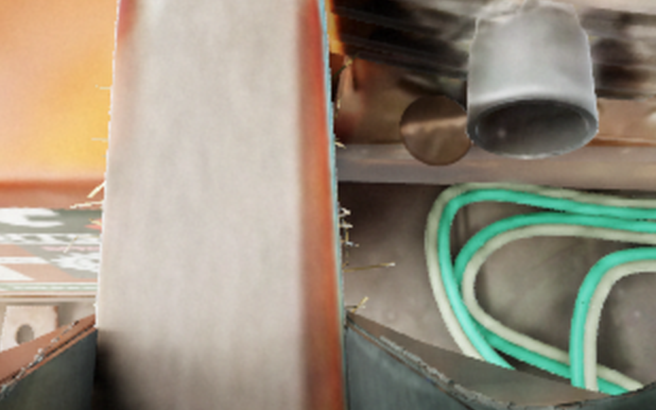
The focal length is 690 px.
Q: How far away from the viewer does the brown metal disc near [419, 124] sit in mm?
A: That's 254 millimetres.
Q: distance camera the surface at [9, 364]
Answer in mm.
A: It's about 73 millimetres away.
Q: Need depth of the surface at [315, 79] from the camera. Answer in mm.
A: The surface at [315, 79] sits about 117 millimetres away.
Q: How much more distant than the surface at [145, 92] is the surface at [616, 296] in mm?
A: That's about 294 millimetres.
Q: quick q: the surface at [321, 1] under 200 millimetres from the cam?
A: Yes
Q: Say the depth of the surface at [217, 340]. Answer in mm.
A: It's roughly 103 millimetres from the lens.
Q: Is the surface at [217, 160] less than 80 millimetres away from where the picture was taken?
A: No
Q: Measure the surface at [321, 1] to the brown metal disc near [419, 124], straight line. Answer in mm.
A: My estimate is 135 millimetres.
